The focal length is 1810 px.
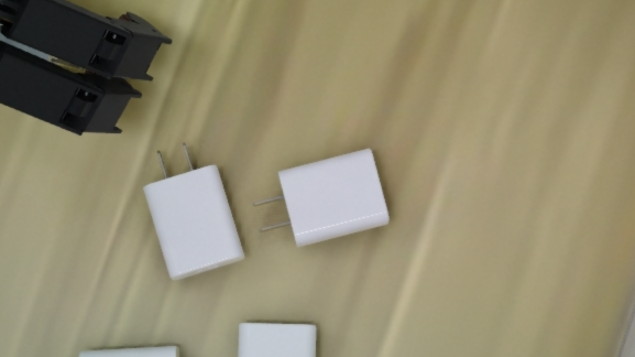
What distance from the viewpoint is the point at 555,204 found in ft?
2.875

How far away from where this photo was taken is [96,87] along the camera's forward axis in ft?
2.453

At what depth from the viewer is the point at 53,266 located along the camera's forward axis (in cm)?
87.3

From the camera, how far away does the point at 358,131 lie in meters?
0.881

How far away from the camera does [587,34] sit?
0.887m

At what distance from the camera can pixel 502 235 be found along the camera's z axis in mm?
874

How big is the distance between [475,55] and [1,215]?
0.244 meters

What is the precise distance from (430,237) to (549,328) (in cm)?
7.2

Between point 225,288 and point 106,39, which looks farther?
point 225,288

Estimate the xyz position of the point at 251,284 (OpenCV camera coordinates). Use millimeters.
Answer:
(-32, 51, 872)

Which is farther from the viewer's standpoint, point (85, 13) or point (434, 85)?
point (434, 85)

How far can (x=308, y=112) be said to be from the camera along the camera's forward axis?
88.2 centimetres

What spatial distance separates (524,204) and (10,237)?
9.82 inches

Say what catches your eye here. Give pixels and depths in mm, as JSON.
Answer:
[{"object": "white plug", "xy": [308, 196], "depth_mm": 854}]

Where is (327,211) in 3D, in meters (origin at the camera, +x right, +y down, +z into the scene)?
(0.005, 0.015, 0.853)

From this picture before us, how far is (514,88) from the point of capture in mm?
884

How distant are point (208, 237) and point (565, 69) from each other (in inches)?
7.61
